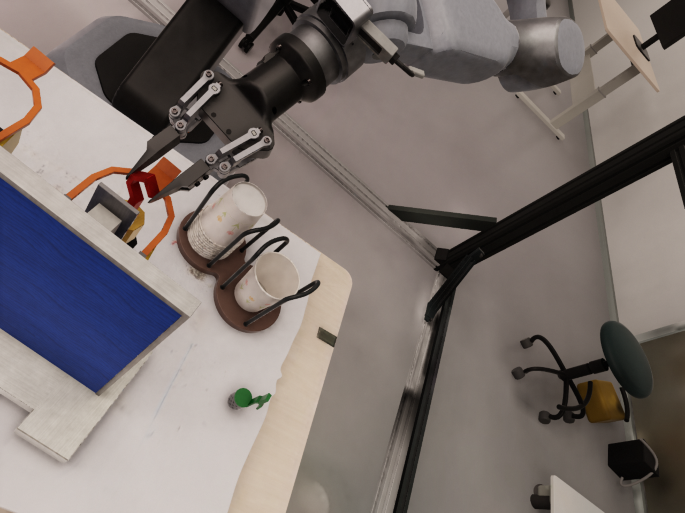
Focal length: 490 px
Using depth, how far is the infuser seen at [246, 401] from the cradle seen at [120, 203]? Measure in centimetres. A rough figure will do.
35

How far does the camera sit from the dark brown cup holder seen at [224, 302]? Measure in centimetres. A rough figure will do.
70

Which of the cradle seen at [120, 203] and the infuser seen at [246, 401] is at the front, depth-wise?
cradle

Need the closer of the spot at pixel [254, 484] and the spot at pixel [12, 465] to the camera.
spot at pixel [12, 465]

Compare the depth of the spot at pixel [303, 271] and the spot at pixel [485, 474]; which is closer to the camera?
spot at pixel [303, 271]

